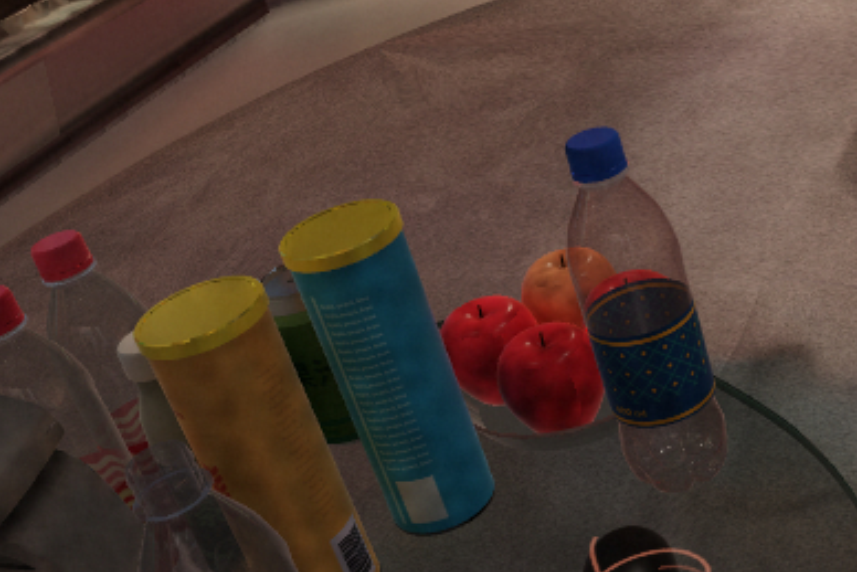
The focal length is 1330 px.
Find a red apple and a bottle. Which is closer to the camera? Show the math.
Red apple: pixel (548, 361), depth ≈ 82.6 cm
Bottle: pixel (654, 369), depth ≈ 74.2 cm
Compare the depths: 74.2 < 82.6
Answer: bottle
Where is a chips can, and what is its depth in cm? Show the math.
Position in the image: (400, 374)
Edges: (330, 207), (445, 532)
Size in pixels = sqrt((445 - 330)^2 + (532 - 207)^2) = 345 px
Actual size ≈ 21.0 cm
Distance = focal length * actual size / size in pixels = 1330 * 21.0 / 345 = 81.0 cm
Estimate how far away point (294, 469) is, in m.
0.72
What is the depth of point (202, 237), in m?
2.49
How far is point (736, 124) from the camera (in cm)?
229.5
